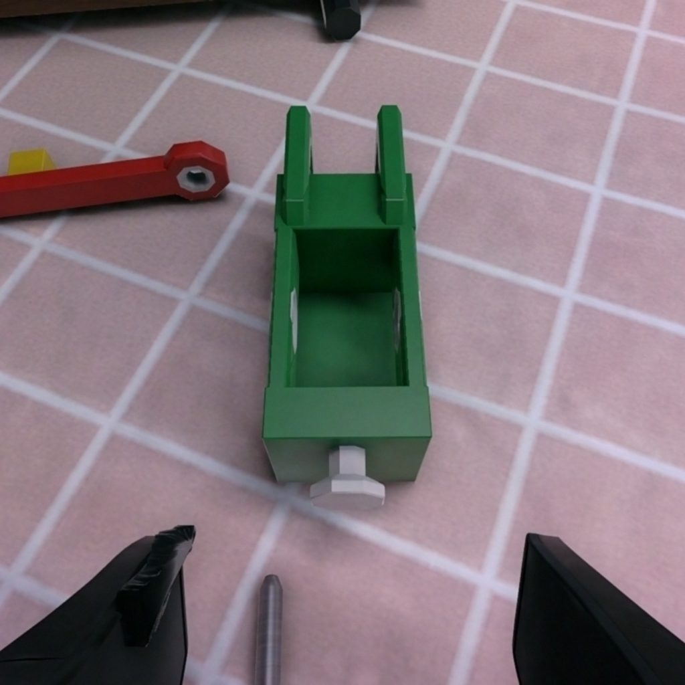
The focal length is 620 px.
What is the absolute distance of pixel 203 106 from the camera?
20.1cm

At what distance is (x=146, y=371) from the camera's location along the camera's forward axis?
0.157 metres

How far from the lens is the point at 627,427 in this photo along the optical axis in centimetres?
15.0

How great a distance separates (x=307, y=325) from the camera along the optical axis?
0.158 metres

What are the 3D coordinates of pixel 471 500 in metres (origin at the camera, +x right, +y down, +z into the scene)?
(0.030, 0.036, 0.142)

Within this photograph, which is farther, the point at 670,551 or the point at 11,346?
the point at 11,346

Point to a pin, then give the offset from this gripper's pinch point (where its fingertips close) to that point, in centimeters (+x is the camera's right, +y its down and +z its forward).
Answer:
(272, 667), offset (-1.4, 2.6, 2.7)

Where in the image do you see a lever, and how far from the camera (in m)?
(33, 169), 0.175 m

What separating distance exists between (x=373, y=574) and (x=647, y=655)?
0.259 ft

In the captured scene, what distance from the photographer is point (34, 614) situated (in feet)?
0.428

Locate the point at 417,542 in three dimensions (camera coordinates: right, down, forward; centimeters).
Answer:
(1.7, 4.4, 13.7)

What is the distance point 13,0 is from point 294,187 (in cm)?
14.2

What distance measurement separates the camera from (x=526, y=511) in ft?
0.461

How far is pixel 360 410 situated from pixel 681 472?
82 millimetres

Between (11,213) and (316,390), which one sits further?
(11,213)

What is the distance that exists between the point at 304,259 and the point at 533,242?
69mm

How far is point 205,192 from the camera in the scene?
0.179 m

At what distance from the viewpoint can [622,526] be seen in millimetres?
139

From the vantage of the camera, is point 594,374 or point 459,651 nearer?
point 459,651
